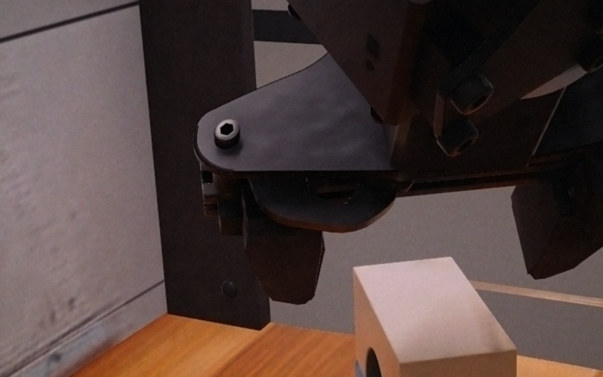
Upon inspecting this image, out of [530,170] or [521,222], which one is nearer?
[530,170]

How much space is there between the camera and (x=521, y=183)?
249mm

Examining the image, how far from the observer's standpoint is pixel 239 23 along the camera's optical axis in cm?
39.0

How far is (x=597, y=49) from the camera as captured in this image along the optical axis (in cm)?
16.2

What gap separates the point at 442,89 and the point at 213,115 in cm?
8.4

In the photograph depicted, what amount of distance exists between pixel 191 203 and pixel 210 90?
45 millimetres

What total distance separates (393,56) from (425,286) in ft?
0.557

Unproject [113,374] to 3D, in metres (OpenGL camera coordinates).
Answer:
(-0.066, -0.065, -0.400)

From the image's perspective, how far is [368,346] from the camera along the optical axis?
1.036 ft

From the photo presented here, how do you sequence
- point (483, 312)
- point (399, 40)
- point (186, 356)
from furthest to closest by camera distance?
point (186, 356), point (483, 312), point (399, 40)

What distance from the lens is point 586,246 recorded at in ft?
0.862

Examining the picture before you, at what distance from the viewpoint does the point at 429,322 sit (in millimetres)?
294

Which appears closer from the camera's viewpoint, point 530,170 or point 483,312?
point 530,170

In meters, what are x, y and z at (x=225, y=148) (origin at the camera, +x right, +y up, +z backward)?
(-0.014, 0.008, -0.219)

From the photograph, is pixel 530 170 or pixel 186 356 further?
pixel 186 356

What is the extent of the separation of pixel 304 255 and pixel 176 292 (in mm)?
203

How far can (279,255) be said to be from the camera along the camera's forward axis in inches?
9.56

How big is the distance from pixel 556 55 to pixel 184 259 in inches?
11.43

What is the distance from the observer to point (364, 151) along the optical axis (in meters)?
0.220

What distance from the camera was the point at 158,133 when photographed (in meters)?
0.420

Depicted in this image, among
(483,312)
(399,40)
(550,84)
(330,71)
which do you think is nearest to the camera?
(399,40)

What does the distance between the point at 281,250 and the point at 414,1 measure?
10.8cm

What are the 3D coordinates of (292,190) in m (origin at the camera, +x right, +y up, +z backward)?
(-0.002, 0.000, -0.225)
